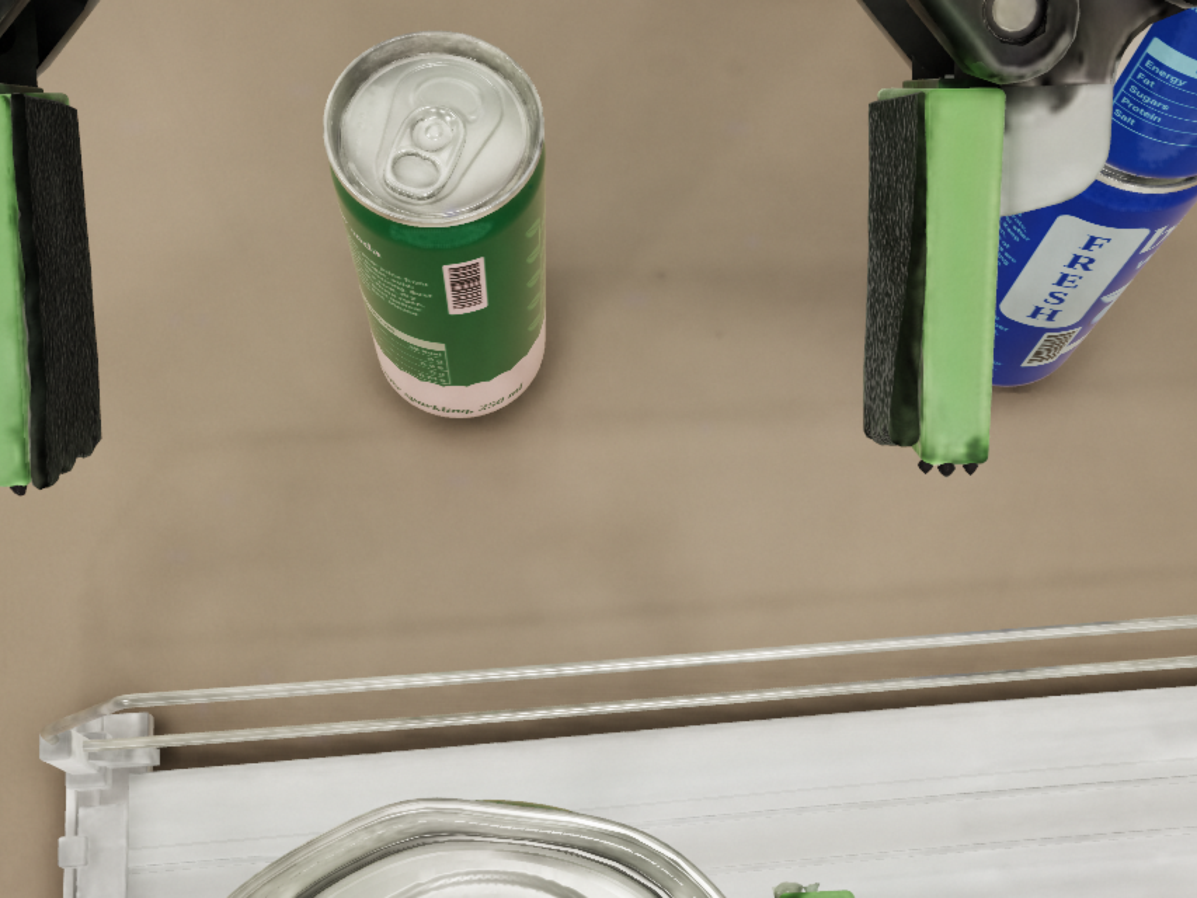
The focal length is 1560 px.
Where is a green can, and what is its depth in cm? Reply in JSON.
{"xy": [420, 197], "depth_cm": 35.8}
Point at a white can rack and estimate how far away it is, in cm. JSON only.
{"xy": [895, 794], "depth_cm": 43.7}
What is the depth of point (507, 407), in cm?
48.0
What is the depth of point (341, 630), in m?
0.46
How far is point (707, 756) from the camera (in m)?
0.44
